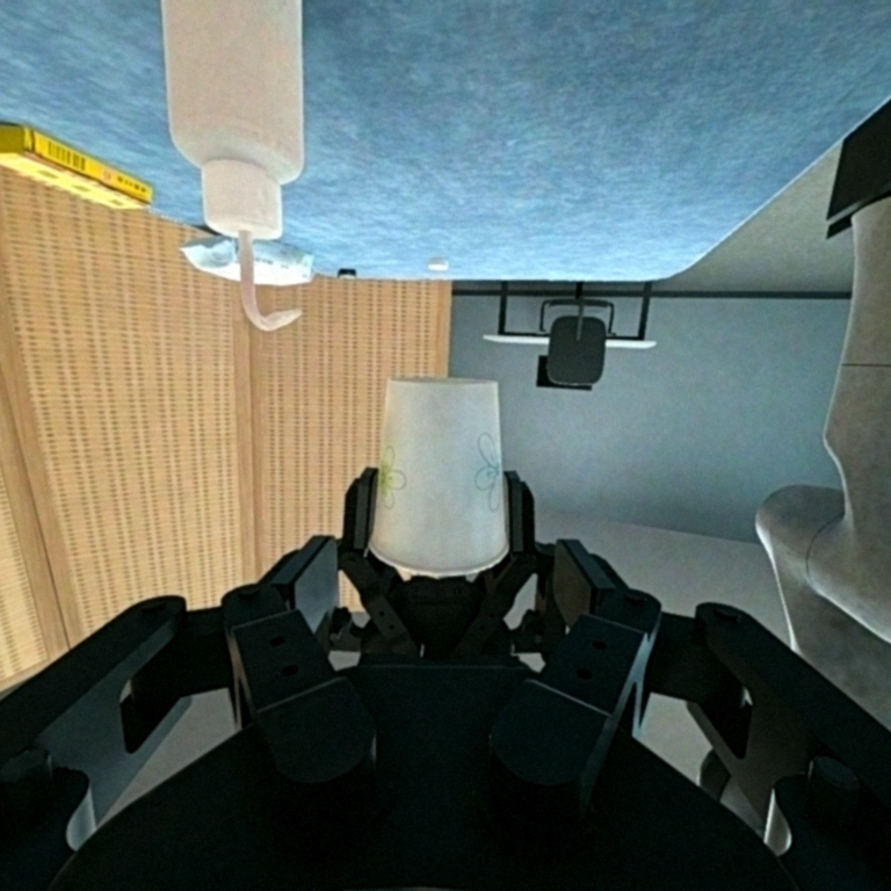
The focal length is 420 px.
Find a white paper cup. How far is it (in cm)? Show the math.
Location: (463, 491)
Endpoints: (439, 377), (439, 575)
Span in pixels = 575 − 377 = 198 px
True span ≈ 8.7 cm
Distance from the camera = focal length × true span / span in pixels = 420 × 8.7 / 198 = 18.5 cm
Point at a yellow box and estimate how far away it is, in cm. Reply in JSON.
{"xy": [55, 168], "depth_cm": 35.9}
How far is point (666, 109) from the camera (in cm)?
26.4
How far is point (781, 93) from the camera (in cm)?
24.3
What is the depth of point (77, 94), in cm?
28.3
